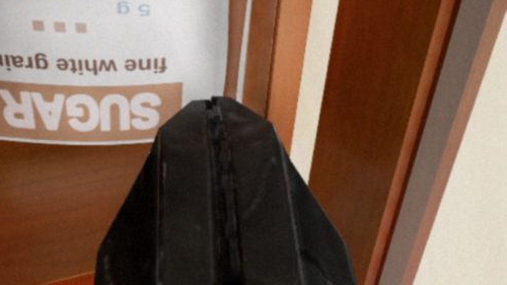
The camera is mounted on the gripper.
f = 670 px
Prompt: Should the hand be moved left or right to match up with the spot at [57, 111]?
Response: left

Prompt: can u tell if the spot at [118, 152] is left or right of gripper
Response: left

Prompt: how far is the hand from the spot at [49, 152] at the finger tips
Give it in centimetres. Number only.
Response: 5

